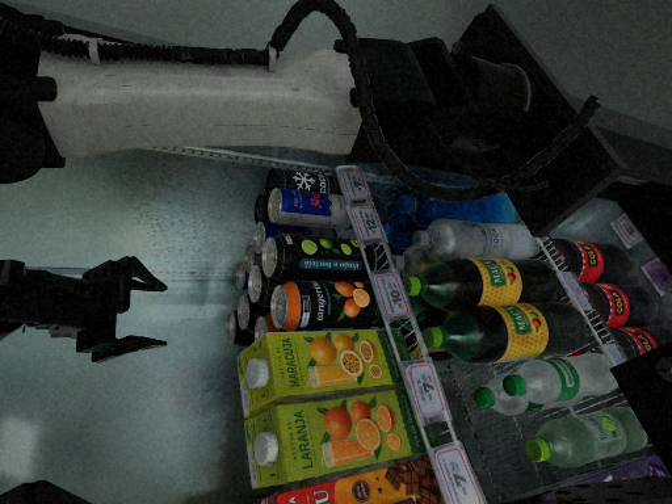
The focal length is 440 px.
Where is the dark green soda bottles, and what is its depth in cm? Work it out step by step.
Location: (542, 319)
Edges: (511, 303), (515, 360)
Size in the image = sqrt((515 - 511)**2 + (360 - 303)**2) = 57 px
Real size ~ 8.7 cm
Distance from the camera = focal length * real size / size in the image = 440 * 8.7 / 57 = 67.2 cm
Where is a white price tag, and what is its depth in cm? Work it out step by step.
Location: (400, 305)
Edges: (376, 300), (405, 289)
Size in the image = sqrt((405 - 376)**2 + (300 - 289)**2) = 31 px
Real size ~ 4.3 cm
Distance from the camera = focal length * real size / size in the image = 440 * 4.3 / 31 = 61.0 cm
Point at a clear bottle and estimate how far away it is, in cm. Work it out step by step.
Location: (586, 370)
Edges: (562, 357), (569, 398)
Size in the image = sqrt((569 - 562)**2 + (398 - 357)**2) = 42 px
Real size ~ 6.0 cm
Distance from the camera = focal length * real size / size in the image = 440 * 6.0 / 42 = 62.9 cm
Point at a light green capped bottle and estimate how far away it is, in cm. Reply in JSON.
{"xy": [582, 441], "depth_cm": 58.7}
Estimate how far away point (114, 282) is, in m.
0.532
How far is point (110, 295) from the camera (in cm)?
52.2
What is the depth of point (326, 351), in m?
0.513
